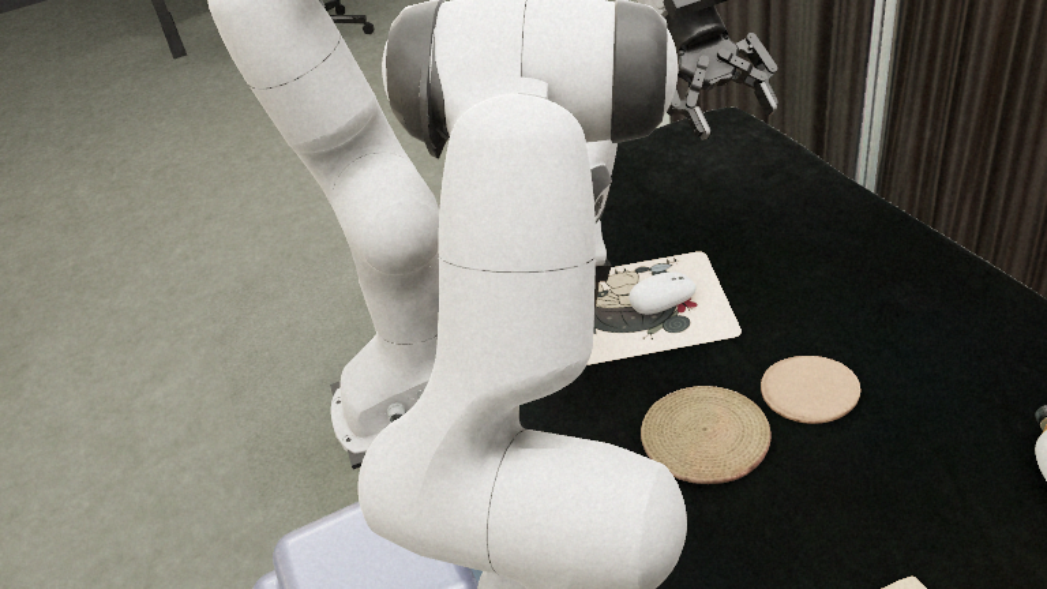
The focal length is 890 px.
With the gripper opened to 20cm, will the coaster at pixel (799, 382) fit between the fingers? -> yes
